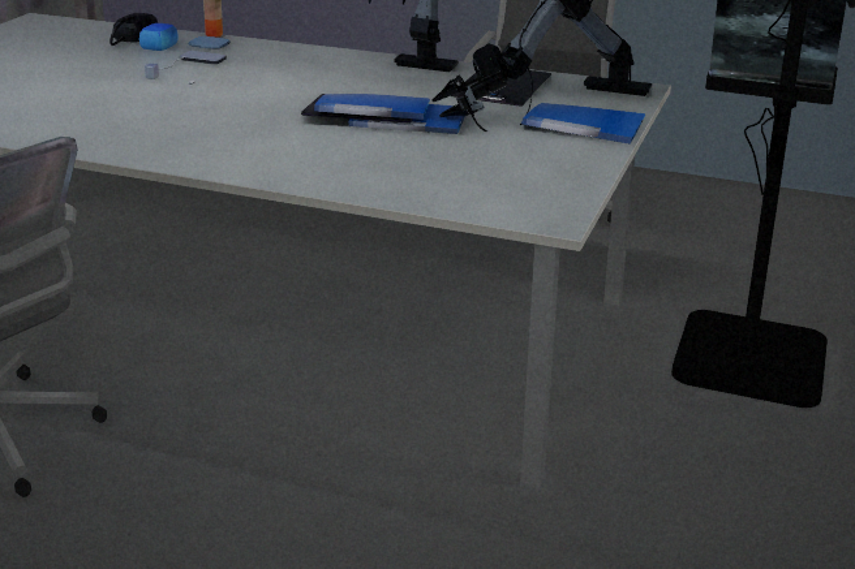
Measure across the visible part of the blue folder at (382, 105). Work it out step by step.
Physical span ≈ 30.9 cm
Endpoints: (318, 100), (427, 109)
Apparent span = √((427 - 318)² + (109 - 100)²) = 109 px
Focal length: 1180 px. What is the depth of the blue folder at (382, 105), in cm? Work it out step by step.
Depth = focal length × physical span / apparent span = 1180 × 30.9 / 109 = 334.5 cm
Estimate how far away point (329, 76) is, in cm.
370.8
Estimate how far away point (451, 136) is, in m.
3.23
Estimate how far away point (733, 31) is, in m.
3.25
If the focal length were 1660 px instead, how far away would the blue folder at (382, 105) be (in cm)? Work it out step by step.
Depth = focal length × physical span / apparent span = 1660 × 30.9 / 109 = 470.6 cm
